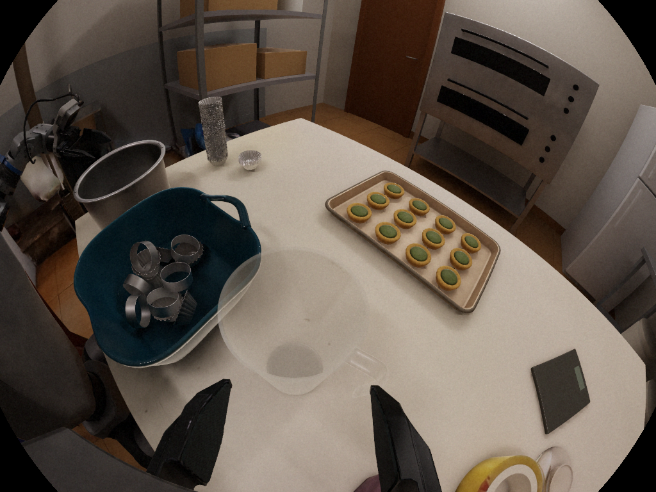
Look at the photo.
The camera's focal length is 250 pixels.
**Question:** Could you tell me how far apart the green tart at (357,216) and the black kitchen scale at (562,400) really are in inches? Roughly is fine. Don't use digits.
**Answer:** Twenty-one inches.

**Question:** Could you tell me how far apart the pastry ring at (176,285) and the clear plastic jug at (284,291) really are in inches? Roughly is fine. Don't use digits.
**Answer:** Seven inches.

**Question:** Could you tell me how far apart the spot at (251,474) and the spot at (278,401) really are in inches? Roughly is fine. Don't use digits.
**Answer:** Four inches.

**Question:** Could you tell me how far apart the spot at (245,432) and the spot at (266,431) really are in inches? Roughly is fine. Don't use digits.
**Answer:** One inch.

**Question:** Could you tell me how far apart the spot at (250,459) and the spot at (93,259) really are in inches? Roughly is fine. Don't use digits.
**Answer:** Fourteen inches.

**Question:** Compute the depth of the spot at (278,401) in camera coordinates. Use inches. Roughly is fine. Don't use digits.
**Answer:** Ten inches.

**Question:** how about the spot at (331,131), is it farther than 60 inches from the camera
Yes or no?
**Answer:** No.

**Question:** please estimate depth for the green tart at (357,216)
Use inches. Roughly is fine. Don't use digits.
**Answer:** Eighteen inches.

